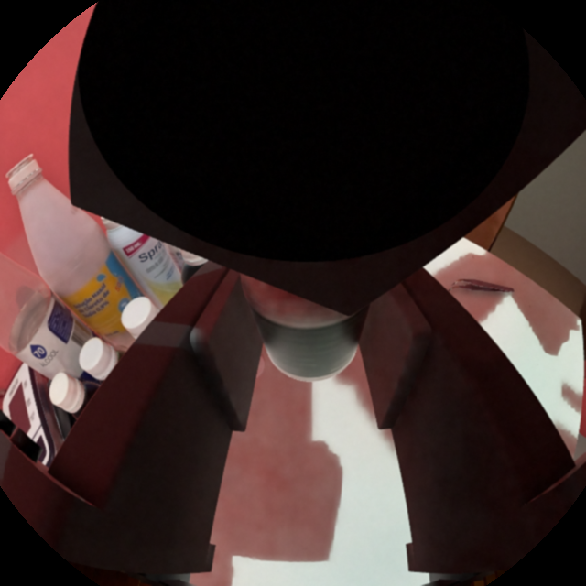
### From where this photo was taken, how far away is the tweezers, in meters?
Approx. 0.23 m.

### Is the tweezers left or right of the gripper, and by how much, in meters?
Right by 0.25 m.

